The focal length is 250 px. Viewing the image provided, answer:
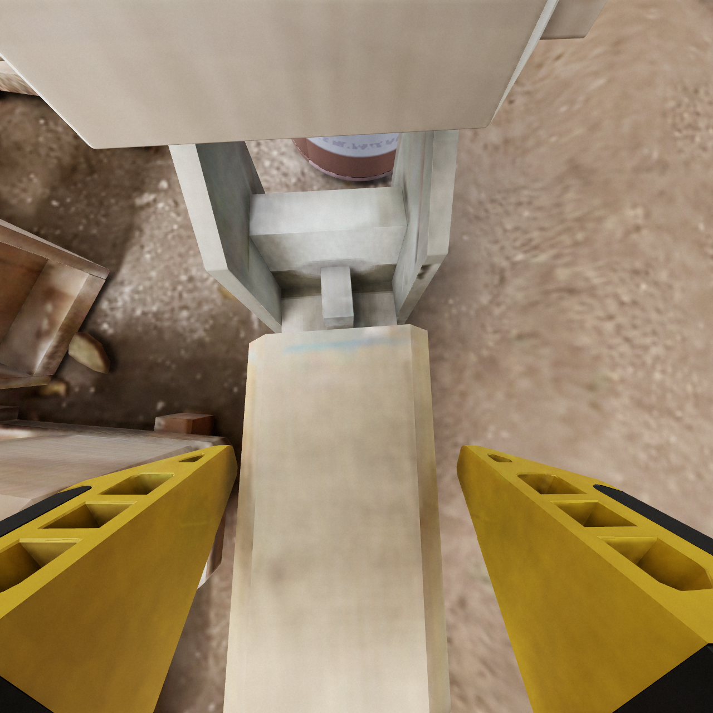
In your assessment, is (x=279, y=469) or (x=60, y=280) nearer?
(x=279, y=469)

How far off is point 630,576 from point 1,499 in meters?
0.16

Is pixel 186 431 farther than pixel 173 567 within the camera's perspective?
Yes

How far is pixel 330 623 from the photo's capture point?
7.1 cm

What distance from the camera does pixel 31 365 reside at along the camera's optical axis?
17.0cm

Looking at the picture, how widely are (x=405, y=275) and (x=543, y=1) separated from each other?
111 mm

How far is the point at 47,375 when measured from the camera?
18.0 centimetres

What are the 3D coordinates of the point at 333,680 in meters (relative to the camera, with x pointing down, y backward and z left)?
(0.090, -0.069, 0.006)

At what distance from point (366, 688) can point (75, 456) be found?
14.8 cm

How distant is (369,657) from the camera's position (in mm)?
70

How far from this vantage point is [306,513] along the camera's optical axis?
76 millimetres

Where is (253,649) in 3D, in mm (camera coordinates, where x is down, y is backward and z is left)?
(82, -70, 29)

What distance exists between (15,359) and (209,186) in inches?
8.13

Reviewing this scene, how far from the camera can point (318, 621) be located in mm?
71

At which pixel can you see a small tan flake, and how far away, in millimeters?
(89, 349), 182 millimeters

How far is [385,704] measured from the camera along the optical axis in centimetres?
6.8

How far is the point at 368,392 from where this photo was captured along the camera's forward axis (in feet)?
0.27

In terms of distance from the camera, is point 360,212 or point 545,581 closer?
point 545,581
